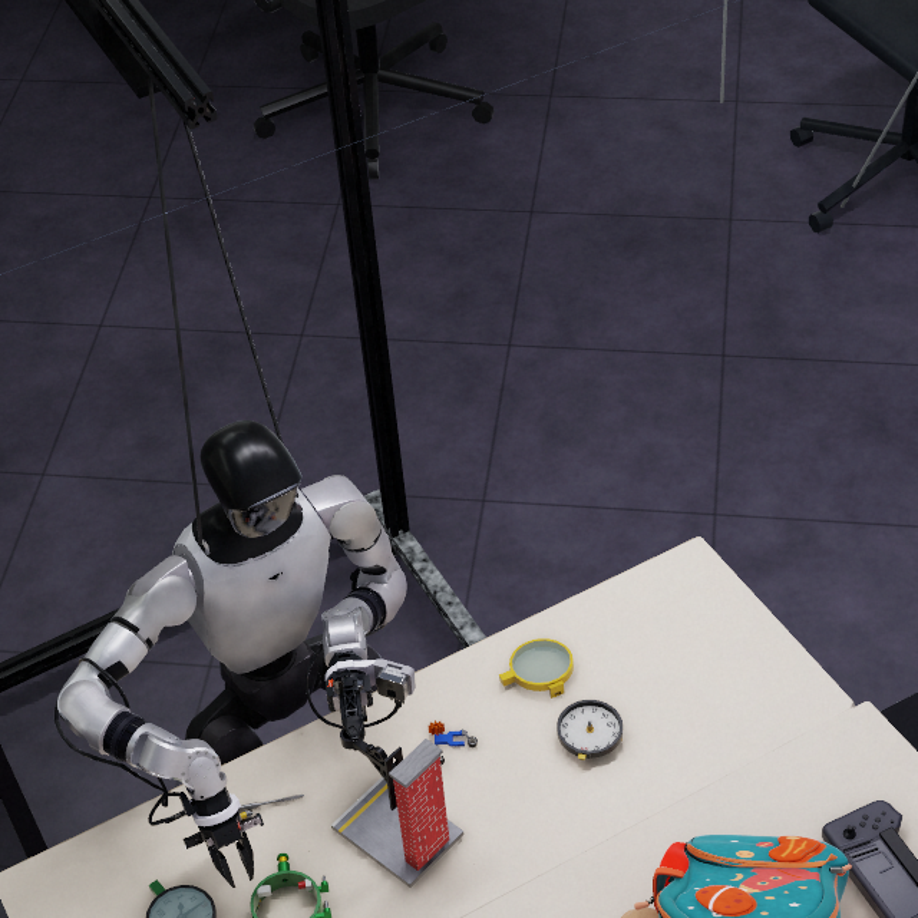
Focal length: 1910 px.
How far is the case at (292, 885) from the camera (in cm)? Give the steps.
Actual span ~ 9.9 cm
Endpoints: (256, 885), (328, 885)
Span in pixels = 328 - 256 = 72 px
Distance from the camera = focal length * actual span / span in pixels = 1910 * 9.9 / 72 = 262.6 cm
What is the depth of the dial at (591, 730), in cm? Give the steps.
Actual span ~ 9.6 cm
Endpoints: (556, 730), (622, 730)
Span in pixels = 622 - 556 = 66 px
Distance from the camera = focal length * actual span / span in pixels = 1910 * 9.6 / 66 = 277.8 cm
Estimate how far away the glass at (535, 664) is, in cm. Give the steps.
Actual span ~ 10.0 cm
Endpoints: (509, 658), (572, 673)
Span in pixels = sqrt((572 - 509)**2 + (673 - 658)**2) = 65 px
Distance from the camera = focal length * actual span / span in pixels = 1910 * 10.0 / 65 = 293.8 cm
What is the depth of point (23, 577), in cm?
410.9
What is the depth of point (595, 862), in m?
2.64
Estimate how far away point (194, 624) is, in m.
2.79
